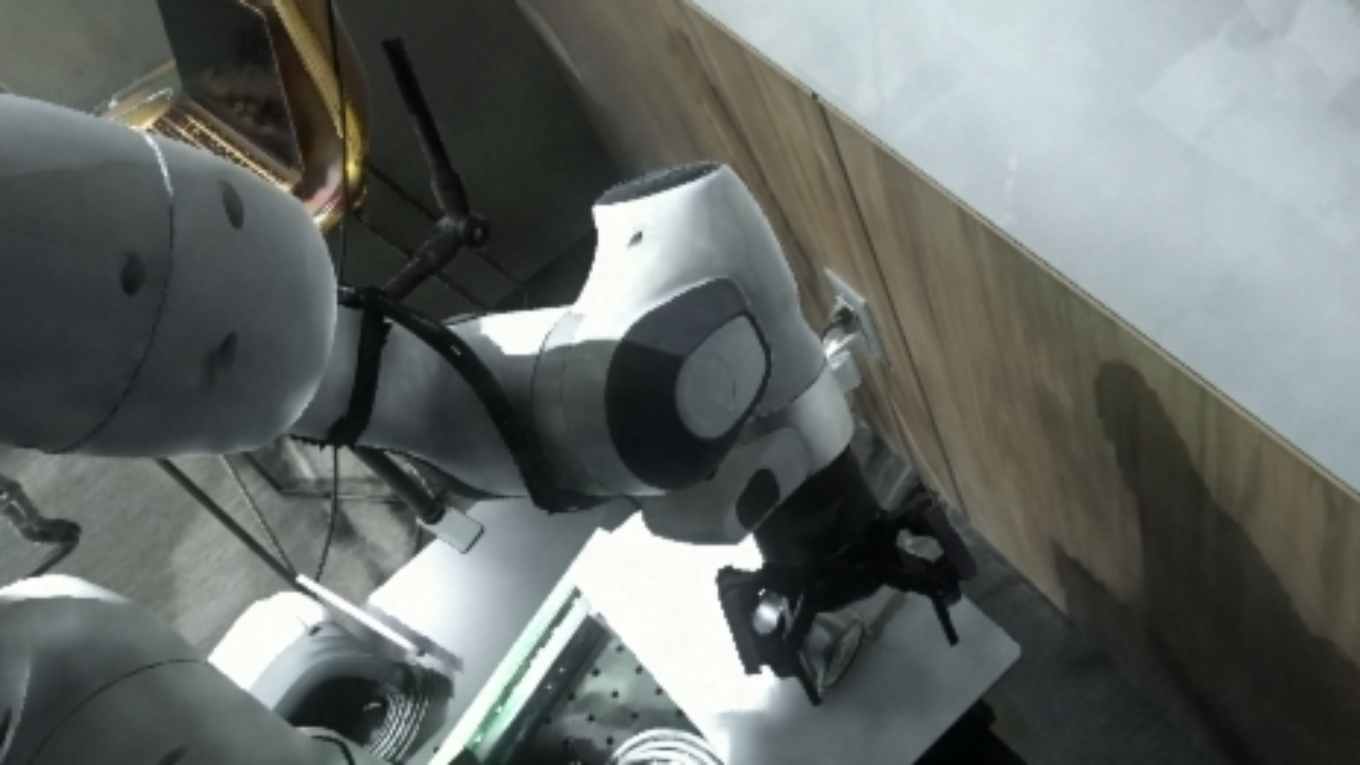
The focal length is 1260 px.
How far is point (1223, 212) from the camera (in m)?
0.690
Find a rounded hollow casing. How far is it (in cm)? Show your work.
Location: (288, 669)
Endpoints: (243, 614), (362, 707)
Size in pixels = √((362 − 243)² + (707 − 614)²) = 151 px
True size ≈ 11.9 cm
Depth = focal length × true size / size in pixels = 1260 × 11.9 / 151 = 99.3 cm
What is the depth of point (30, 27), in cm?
156.8
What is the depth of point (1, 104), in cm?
37.1
